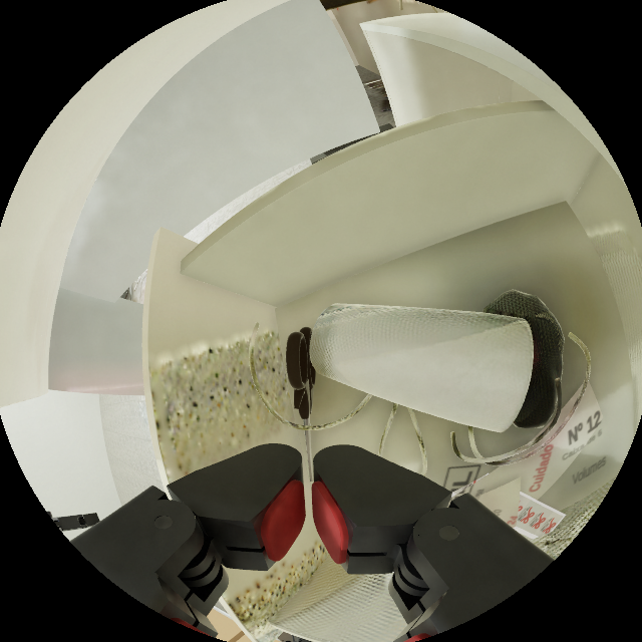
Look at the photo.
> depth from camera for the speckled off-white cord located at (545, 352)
11.1 centimetres
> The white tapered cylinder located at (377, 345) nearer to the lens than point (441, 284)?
yes
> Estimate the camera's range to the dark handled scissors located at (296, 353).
17.2 centimetres
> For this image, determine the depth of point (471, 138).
8.6 centimetres
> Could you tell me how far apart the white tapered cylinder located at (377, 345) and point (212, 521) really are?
13.1 centimetres
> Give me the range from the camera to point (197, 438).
13.4 centimetres
